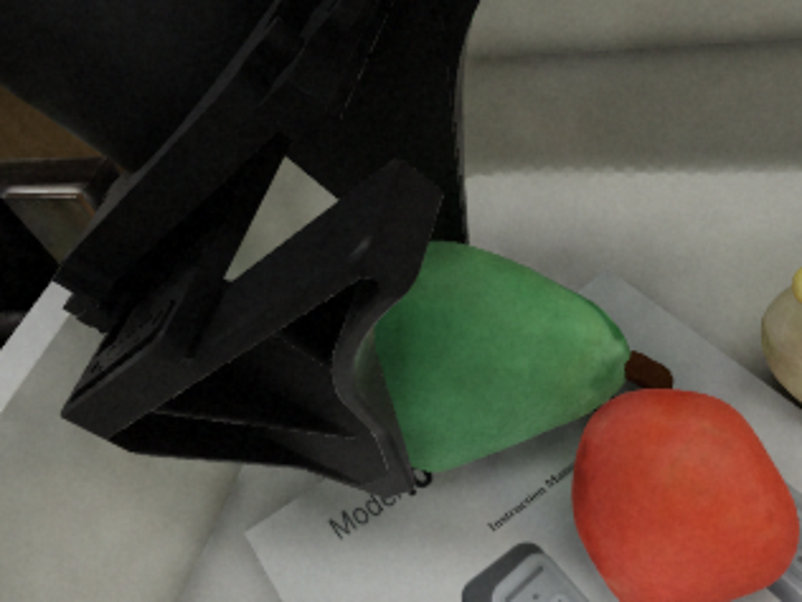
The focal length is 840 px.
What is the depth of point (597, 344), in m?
0.236
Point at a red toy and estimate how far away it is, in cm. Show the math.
Position in the image: (671, 506)
Endpoints: (624, 393), (728, 601)
Apparent size = √((728 − 624)² + (601 − 393)²) = 233 px
True size ≈ 5.3 cm
Distance = focal length × true size / apparent size = 840 × 5.3 / 233 = 19.1 cm
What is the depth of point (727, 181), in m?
0.322
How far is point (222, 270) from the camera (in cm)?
16.0
